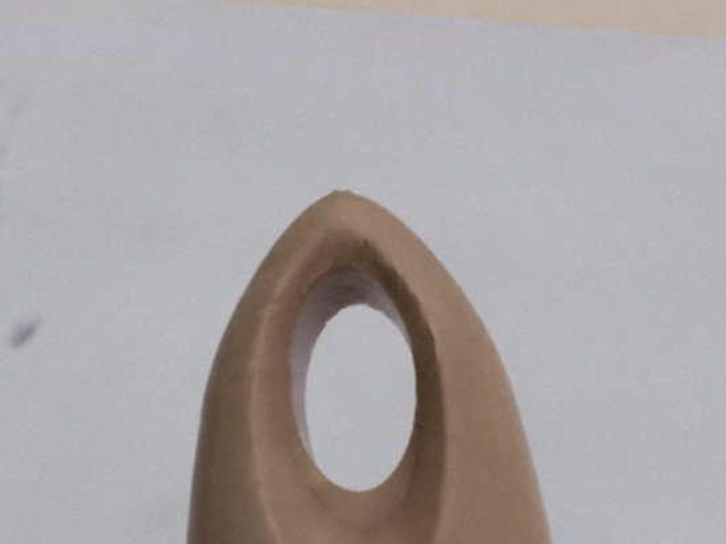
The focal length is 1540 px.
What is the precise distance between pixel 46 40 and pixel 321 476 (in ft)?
0.94

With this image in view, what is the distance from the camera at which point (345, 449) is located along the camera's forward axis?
28.5 cm

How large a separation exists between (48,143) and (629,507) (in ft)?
0.50

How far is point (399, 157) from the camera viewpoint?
1.061 feet

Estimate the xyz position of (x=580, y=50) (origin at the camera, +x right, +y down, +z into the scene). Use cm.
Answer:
(4.7, -4.7, 33.2)

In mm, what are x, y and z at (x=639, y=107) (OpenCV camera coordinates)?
(57, -34, 320)

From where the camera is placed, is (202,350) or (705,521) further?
(202,350)

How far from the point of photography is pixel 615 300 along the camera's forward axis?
0.29m

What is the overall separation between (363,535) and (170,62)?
27.1 centimetres

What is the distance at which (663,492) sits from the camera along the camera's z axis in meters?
0.27

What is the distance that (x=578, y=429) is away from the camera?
28.0 cm

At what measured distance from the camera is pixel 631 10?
36.4 centimetres

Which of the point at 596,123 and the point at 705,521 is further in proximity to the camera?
the point at 596,123

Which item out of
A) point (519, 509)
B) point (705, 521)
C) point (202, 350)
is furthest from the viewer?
point (202, 350)

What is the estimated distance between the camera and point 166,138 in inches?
13.27

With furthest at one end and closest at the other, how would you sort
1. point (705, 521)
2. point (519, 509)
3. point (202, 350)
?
1. point (202, 350)
2. point (705, 521)
3. point (519, 509)

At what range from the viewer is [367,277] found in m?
0.10

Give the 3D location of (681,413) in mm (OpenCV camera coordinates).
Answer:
(58, 26, 278)

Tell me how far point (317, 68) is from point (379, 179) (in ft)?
0.12

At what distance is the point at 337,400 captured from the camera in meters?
0.29

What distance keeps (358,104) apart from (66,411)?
0.298ft

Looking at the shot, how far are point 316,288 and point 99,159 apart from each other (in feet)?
0.81
